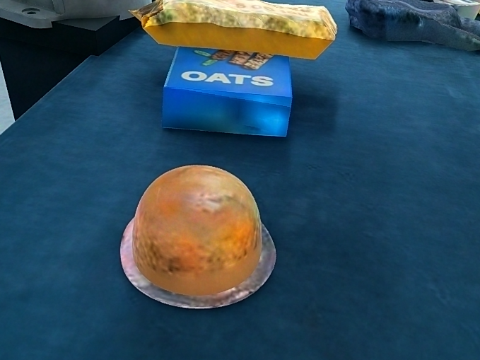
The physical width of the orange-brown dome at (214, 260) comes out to 8.2 cm.
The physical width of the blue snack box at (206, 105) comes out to 9.8 cm.
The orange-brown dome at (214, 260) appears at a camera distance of 25.2 cm.
